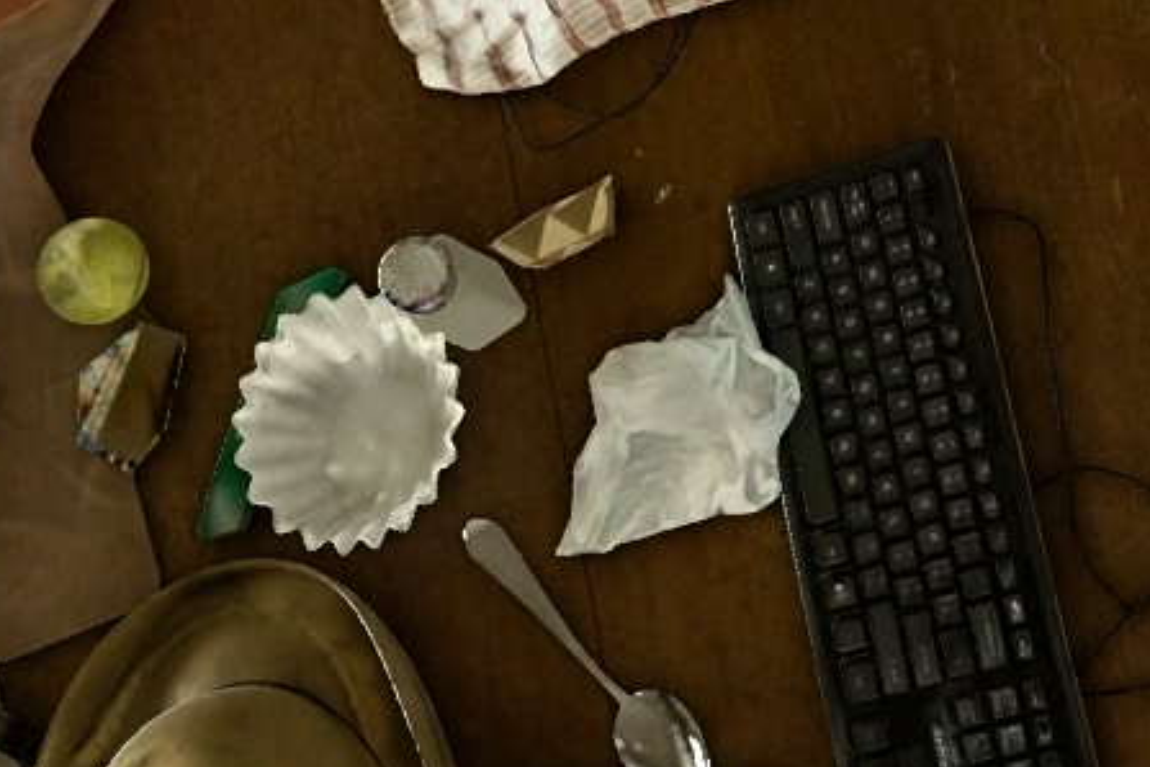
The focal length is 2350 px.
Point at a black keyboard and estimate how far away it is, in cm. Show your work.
Position in the image: (863, 320)
Edges: (800, 594), (1041, 536)
Span in pixels = sqrt((1041 - 800)^2 + (594 - 536)^2) = 248 px
Physical span: about 14.2 cm
Distance = focal length * physical span / span in pixels = 2350 * 14.2 / 248 = 134.6 cm
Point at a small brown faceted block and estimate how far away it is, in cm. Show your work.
Position in the image: (122, 436)
Edges: (110, 460), (141, 321)
Span in pixels = sqrt((141 - 110)^2 + (460 - 321)^2) = 142 px
Physical span: about 8.5 cm
Distance = focal length * physical span / span in pixels = 2350 * 8.5 / 142 = 140.7 cm
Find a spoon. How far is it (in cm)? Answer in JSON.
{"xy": [662, 724], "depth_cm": 132.1}
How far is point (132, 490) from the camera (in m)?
1.424
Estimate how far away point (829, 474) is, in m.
1.323
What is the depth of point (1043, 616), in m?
1.275
